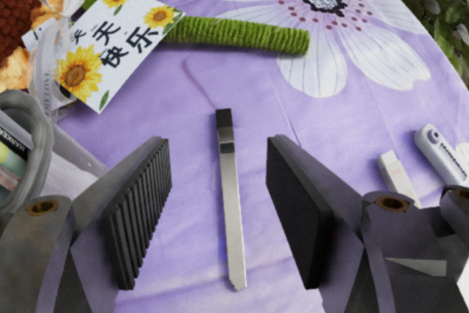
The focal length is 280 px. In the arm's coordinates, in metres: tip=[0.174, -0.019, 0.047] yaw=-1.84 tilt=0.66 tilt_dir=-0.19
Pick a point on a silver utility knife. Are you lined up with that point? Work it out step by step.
Silver utility knife: at (229, 211)
Where the gripper would land, going straight down: (227, 201)
Offset right in the image ≈ 0.001 m
Offset up in the image ≈ -0.006 m
Image right, in the arm's axes = (cos(yaw), sin(yaw)) = (cos(-1.84), sin(-1.84)) = (-0.266, -0.964)
Image up, in the arm's axes = (-sin(yaw), cos(yaw)) = (0.964, -0.266)
Move = offset right × image right + offset up × image up = 0.001 × (-0.266, -0.964) + (-0.006) × (0.964, -0.266) = (-0.006, 0.001) m
Goal = tip + move = (0.174, -0.019) + (-0.006, 0.001) = (0.168, -0.018) m
Distance to move = √((-0.006)² + 0.001²) = 0.006 m
Lined up (within 0.02 m)? 0.006 < 0.02, so yes
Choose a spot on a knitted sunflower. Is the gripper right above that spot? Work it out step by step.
Knitted sunflower: at (12, 35)
Where the gripper would land, going straight down: (227, 201)
Offset right in the image ≈ -0.203 m
Offset up in the image ≈ 0.150 m
Image right, in the arm's axes = (cos(yaw), sin(yaw)) = (cos(-1.84), sin(-1.84)) = (-0.266, -0.964)
Image up, in the arm's axes = (-sin(yaw), cos(yaw)) = (0.964, -0.266)
Move = offset right × image right + offset up × image up = -0.203 × (-0.266, -0.964) + 0.150 × (0.964, -0.266) = (0.199, 0.156) m
Goal = tip + move = (0.174, -0.019) + (0.199, 0.156) = (0.373, 0.137) m
Distance to move = √(0.199² + 0.156²) = 0.253 m
Lined up (within 0.02 m)? 0.253 ≥ 0.02, so no
